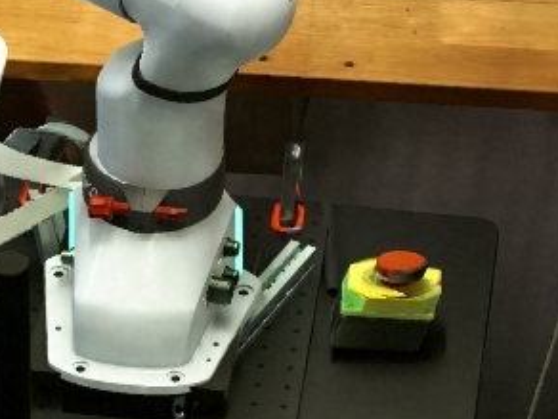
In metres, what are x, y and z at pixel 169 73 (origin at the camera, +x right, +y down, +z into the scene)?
(-0.089, -0.110, 3.583)

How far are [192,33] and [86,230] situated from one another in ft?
0.81

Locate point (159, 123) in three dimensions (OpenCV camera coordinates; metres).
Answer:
(-0.098, -0.071, 3.629)

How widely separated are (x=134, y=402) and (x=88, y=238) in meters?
0.14

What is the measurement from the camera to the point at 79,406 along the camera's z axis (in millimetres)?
3707

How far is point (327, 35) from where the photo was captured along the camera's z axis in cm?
409.9

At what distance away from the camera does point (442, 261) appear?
12.844ft

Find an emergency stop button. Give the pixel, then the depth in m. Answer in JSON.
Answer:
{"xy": [406, 305], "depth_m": 3.751}

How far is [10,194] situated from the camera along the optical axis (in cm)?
395.6

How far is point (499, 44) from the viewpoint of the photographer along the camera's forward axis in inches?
161.14

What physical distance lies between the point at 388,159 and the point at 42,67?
1.43m

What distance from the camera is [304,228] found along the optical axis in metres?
3.92

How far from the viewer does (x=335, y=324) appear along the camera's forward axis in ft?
12.43

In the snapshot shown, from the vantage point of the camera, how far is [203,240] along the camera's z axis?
369.8 cm
